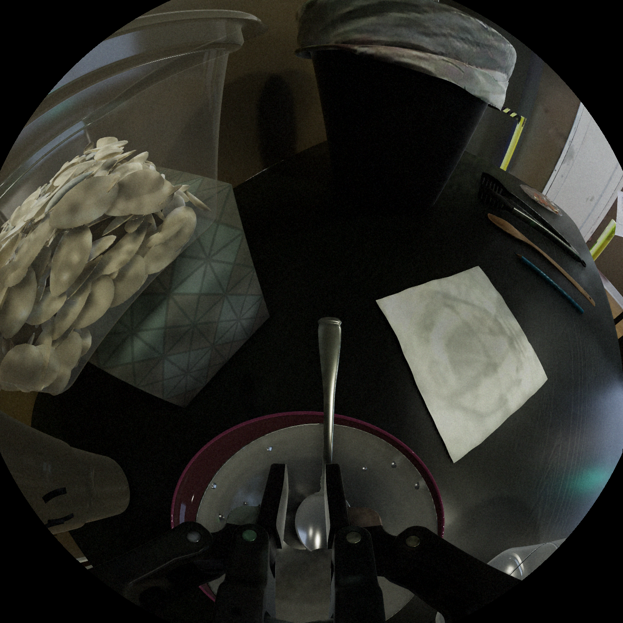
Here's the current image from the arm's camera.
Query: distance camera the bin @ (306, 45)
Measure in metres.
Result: 0.13 m
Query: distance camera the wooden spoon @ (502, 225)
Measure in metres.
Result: 0.29 m
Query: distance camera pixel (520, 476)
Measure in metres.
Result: 0.11 m
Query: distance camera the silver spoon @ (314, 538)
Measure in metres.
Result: 0.10 m
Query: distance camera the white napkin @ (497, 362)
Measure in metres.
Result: 0.18 m
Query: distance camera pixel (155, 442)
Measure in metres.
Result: 0.15 m
